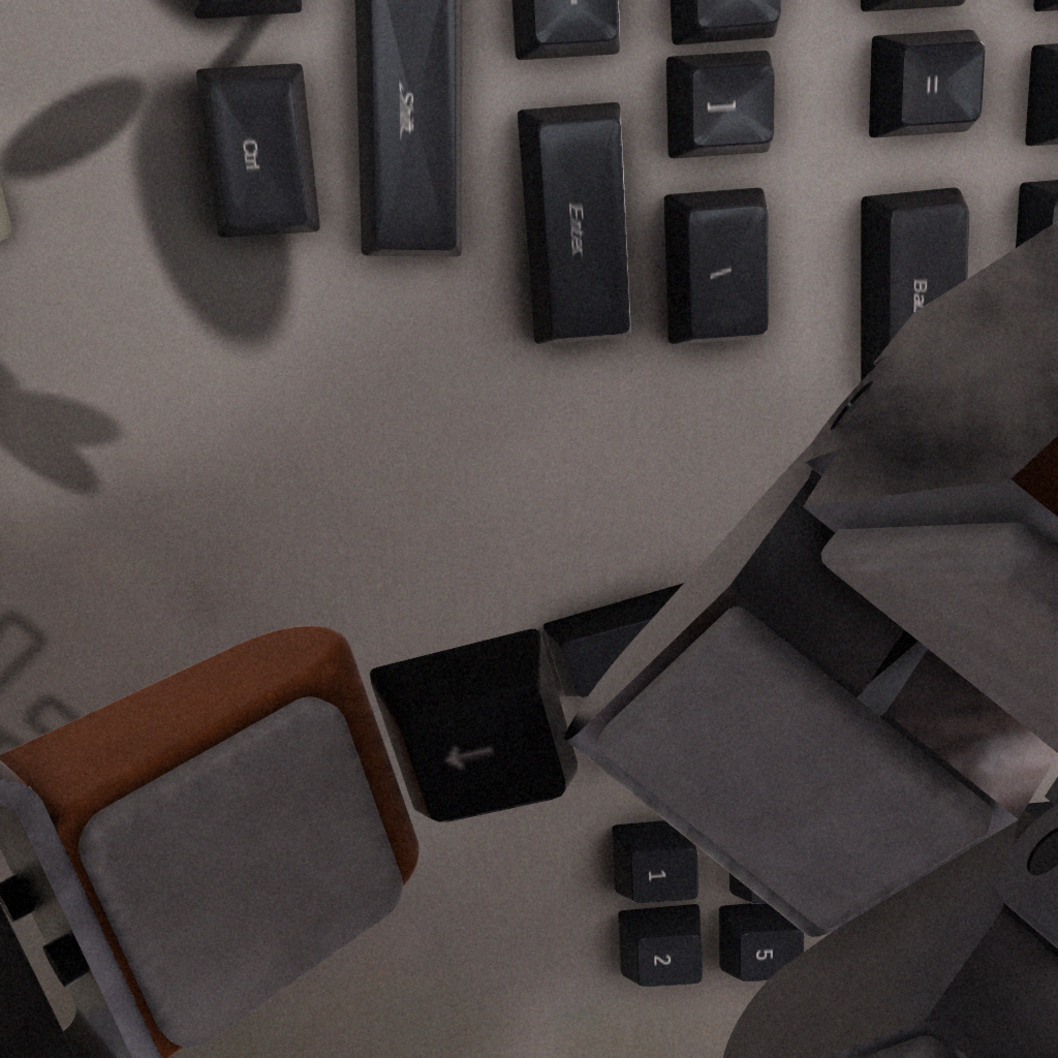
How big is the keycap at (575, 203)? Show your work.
Actual size: about 4.0 cm
Edges: (568, 105), (585, 339)
Size in pixels = sqrt((585 - 568)^2 + (339 - 105)^2) = 235 px
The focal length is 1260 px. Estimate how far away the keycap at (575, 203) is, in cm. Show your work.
Distance from the camera = focal length * actual size / size in pixels = 1260 * 4.0 / 235 = 21.4 cm
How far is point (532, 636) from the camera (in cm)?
12.4
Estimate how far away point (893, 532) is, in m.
0.070
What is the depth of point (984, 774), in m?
0.097
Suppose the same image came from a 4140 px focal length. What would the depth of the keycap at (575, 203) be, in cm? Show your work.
Distance from the camera = focal length * actual size / size in pixels = 4140 * 4.0 / 235 = 70.5 cm
